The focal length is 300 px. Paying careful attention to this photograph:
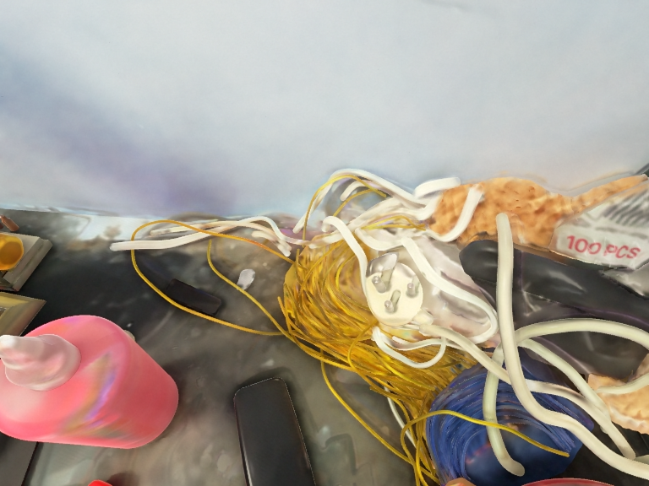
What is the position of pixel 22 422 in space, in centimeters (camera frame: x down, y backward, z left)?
(7.2, -11.9, 12.1)

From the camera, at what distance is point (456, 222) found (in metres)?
0.275

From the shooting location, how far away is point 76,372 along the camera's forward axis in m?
0.130

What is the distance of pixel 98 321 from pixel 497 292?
23.4 cm

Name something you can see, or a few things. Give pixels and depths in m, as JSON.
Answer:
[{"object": "small black block", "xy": [199, 299], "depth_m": 0.282}, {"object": "white power cord", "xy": [402, 305], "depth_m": 0.240}, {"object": "yellow wire coil", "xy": [335, 271], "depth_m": 0.290}]

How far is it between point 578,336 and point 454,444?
0.135m

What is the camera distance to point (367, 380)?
0.242 metres

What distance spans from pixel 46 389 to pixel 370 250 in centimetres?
24.9

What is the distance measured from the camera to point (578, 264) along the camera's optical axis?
23.5 centimetres

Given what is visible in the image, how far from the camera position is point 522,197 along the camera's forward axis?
0.823ft

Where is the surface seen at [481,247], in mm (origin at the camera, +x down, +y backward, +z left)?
(4, -245, -129)

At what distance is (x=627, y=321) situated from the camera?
224 millimetres

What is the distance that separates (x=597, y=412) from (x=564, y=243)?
0.135 meters

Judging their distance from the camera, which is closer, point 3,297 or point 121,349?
point 121,349

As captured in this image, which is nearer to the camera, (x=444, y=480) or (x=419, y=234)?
(x=444, y=480)

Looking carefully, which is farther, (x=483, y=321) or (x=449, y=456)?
(x=483, y=321)

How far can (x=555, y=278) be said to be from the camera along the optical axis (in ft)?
0.748

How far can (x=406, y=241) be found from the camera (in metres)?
0.275
